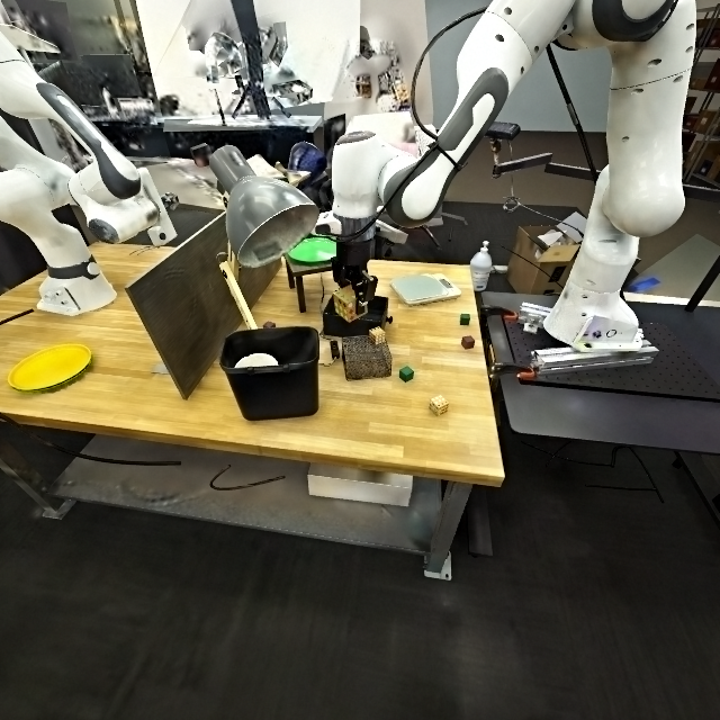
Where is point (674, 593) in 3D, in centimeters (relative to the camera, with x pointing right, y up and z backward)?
(101.0, -75.0, -117.7)

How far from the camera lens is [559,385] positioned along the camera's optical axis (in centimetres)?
87.0

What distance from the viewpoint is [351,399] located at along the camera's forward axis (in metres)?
0.847

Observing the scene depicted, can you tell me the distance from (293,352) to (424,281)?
23.74 inches

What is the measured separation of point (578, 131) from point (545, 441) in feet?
4.161

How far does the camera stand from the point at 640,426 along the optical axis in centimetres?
78.2

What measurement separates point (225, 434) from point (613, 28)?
0.932 m

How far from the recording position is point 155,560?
125.9 centimetres

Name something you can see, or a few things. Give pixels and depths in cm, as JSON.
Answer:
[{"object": "black trash bin", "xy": [281, 399], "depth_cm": 75.4}, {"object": "patterned cube", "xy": [345, 294], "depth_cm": 83.7}, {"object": "kitchen scale", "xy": [408, 285], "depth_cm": 121.1}, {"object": "yellow plate", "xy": [35, 374], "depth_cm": 89.8}, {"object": "desk lamp", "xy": [271, 233], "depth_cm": 65.2}, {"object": "small dark wooden stool", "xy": [307, 267], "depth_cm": 105.2}]

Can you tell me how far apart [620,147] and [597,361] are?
460 mm

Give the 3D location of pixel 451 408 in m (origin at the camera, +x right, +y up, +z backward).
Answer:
(0.206, -0.110, -0.825)

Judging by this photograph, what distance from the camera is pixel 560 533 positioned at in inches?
52.14

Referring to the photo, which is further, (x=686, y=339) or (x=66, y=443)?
(x=66, y=443)

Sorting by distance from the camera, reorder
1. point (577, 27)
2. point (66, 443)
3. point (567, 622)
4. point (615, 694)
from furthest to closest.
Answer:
point (66, 443), point (567, 622), point (615, 694), point (577, 27)

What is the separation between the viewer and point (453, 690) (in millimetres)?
1000

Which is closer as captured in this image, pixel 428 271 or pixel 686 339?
pixel 686 339

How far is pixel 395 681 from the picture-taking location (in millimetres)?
1015

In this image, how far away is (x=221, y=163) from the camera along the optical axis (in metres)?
0.560
